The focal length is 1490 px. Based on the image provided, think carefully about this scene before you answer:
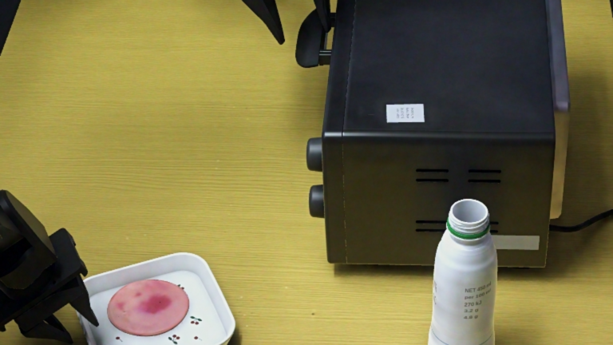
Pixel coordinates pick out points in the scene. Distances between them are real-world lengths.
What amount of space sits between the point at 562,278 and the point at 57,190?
581mm

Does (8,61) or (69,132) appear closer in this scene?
(69,132)

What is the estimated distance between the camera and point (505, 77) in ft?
5.008

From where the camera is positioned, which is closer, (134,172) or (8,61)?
(134,172)

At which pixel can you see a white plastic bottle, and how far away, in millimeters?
[462,265], 1385 millimeters

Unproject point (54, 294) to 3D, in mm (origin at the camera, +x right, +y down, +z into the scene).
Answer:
(-241, 117, 1427)

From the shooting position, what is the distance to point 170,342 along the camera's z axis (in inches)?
59.83

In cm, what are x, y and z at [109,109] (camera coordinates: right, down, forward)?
(-24.2, -7.8, 183.2)

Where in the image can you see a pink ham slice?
(142, 310)

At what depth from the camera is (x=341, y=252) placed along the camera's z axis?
1565 mm

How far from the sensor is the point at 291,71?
1883 millimetres

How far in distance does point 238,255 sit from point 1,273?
31.8cm

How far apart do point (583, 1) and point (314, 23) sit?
499mm

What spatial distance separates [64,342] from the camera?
4.896ft

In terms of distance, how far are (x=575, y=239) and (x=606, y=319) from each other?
123 millimetres

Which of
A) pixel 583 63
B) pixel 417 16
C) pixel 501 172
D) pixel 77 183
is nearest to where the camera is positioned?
pixel 501 172

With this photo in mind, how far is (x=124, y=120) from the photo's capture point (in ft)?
5.953

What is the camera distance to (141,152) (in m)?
1.765

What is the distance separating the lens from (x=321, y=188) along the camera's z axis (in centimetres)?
155.6
